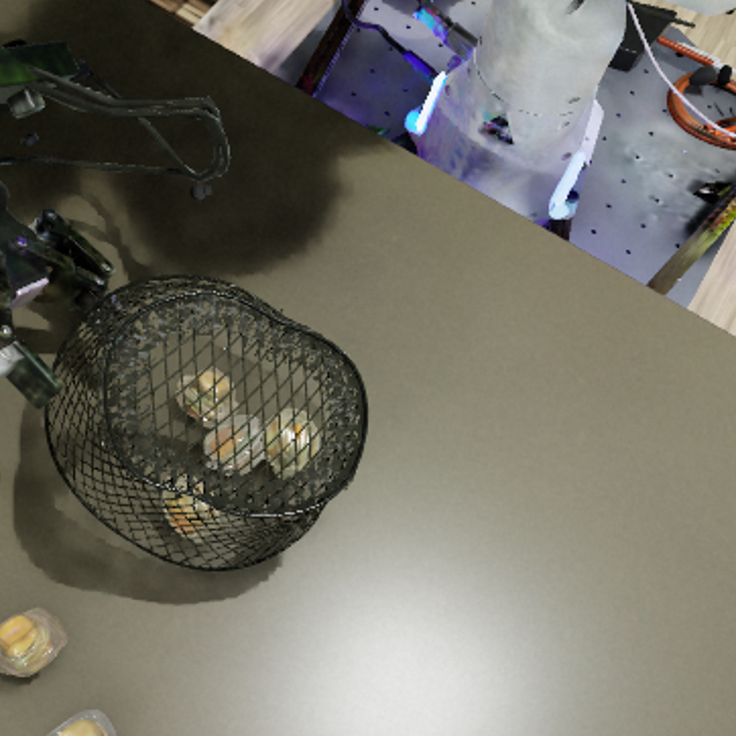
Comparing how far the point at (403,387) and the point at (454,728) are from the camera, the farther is the point at (403,387).
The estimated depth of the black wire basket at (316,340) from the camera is 64 cm.
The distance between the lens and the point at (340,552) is 73 cm.
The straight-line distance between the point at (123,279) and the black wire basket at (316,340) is 22 cm.
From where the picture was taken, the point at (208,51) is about 92 cm away.
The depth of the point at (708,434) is 83 cm.
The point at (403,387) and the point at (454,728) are 24 cm apart.
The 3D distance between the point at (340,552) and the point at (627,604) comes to 20 cm.
